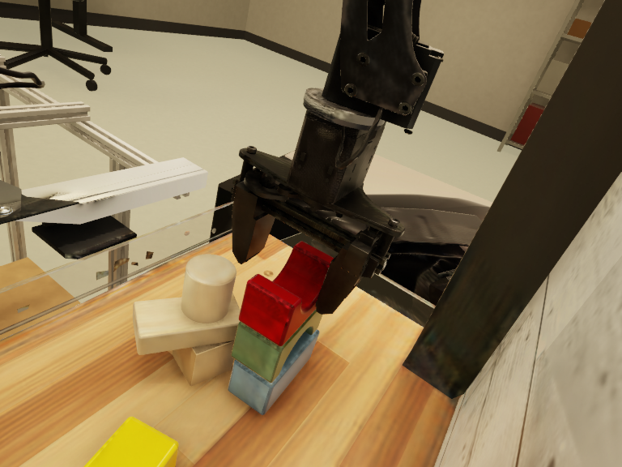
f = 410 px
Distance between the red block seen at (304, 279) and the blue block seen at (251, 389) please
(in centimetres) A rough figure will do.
7 centimetres
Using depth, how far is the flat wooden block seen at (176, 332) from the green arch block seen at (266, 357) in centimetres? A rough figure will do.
5 centimetres
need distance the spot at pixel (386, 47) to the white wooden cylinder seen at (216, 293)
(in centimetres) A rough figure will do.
15 centimetres
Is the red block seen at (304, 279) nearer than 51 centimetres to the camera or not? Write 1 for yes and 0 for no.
1
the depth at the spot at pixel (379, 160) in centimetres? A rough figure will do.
88 centimetres
